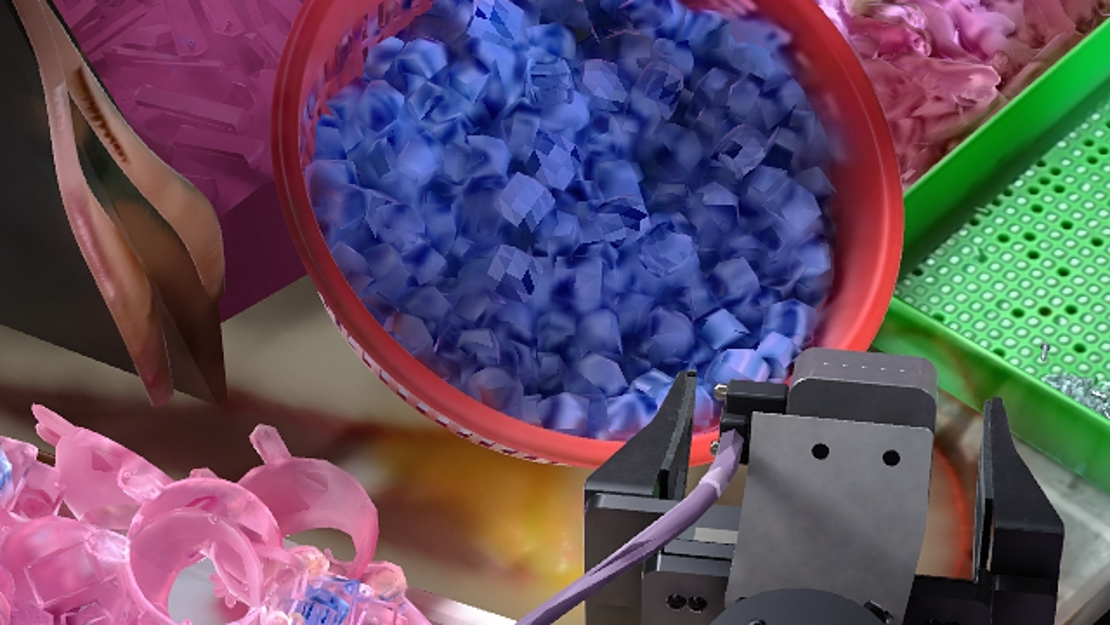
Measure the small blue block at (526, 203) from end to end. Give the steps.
True size ~ 1.8 cm
Opposite edges: (505, 187), (546, 218)
Size in the image = sqrt((546 - 505)**2 + (218 - 187)**2) = 51 px
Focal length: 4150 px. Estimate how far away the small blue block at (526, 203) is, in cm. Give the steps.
Distance = focal length * true size / size in the image = 4150 * 1.8 / 51 = 146.5 cm
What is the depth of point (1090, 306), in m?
1.537
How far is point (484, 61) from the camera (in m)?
1.481
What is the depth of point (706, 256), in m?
1.484
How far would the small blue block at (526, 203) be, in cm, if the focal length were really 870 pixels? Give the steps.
Distance = focal length * true size / size in the image = 870 * 1.8 / 51 = 30.7 cm
